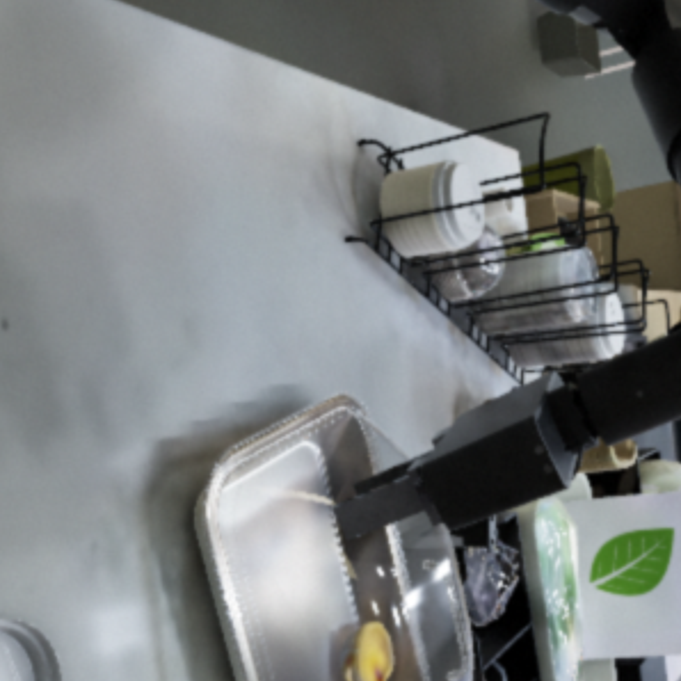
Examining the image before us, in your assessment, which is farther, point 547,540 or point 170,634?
point 547,540

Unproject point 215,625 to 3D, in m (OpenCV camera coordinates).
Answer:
(-0.099, 0.227, 0.751)

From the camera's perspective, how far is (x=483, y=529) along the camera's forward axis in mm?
595

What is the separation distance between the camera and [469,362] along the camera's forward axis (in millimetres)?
1219

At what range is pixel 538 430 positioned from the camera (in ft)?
1.682

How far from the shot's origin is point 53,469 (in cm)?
63.8

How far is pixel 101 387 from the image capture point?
0.684 meters

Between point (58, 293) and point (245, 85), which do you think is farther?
point (245, 85)

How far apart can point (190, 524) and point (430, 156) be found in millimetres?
626

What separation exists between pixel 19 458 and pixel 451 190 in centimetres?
53.2

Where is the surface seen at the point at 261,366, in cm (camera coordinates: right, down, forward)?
(-6.9, 2.4, 84.7)

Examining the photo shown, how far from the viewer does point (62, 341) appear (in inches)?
26.00

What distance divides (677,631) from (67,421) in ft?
2.757

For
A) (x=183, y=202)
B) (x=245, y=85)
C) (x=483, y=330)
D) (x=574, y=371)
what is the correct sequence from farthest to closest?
(x=574, y=371) > (x=483, y=330) > (x=245, y=85) > (x=183, y=202)

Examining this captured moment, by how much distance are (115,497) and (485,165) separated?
0.831m

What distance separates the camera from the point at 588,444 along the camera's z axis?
0.564 meters

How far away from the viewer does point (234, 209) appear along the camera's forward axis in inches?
33.20
